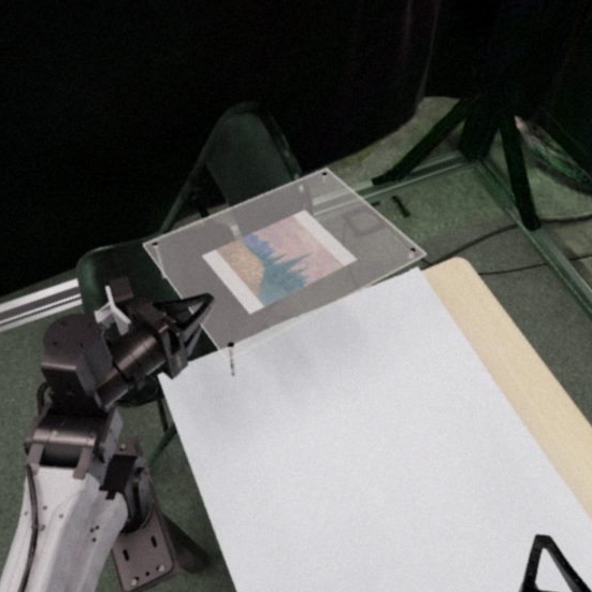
- the surface at [482, 138] distance from lens (feet): 6
- camera range to the surface at [559, 107] (feet): 6
- greater camera distance (the surface at [490, 2], the surface at [254, 68]): surface at [490, 2]
